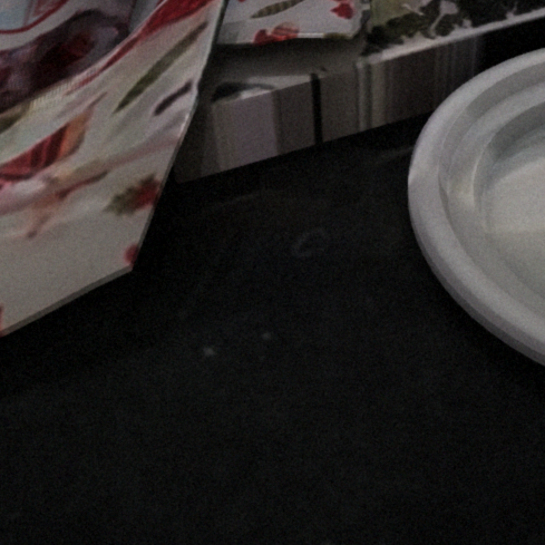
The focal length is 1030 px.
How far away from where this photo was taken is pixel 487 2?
359mm

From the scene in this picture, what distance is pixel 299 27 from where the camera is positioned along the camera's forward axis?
334 mm

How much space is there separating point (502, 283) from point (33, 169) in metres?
0.140

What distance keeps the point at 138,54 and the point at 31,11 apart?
0.056 m

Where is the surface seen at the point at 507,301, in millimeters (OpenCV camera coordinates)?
(63, 8, 272)

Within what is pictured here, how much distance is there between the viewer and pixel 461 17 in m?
0.354

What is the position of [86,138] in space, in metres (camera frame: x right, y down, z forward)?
(-0.055, -0.040, 0.308)

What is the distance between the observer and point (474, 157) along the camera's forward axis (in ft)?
1.054

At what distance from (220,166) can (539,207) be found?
4.21 inches

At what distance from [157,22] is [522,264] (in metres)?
0.137

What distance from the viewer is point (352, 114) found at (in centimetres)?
35.1

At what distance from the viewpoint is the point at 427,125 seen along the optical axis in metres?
0.324

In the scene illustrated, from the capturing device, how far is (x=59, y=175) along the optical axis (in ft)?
0.991

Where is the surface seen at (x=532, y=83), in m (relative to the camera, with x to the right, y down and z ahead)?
(0.088, -0.064, 0.342)

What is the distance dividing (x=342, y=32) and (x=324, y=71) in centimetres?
1.5

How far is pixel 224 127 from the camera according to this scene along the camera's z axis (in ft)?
1.102

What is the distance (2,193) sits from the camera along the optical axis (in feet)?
0.991
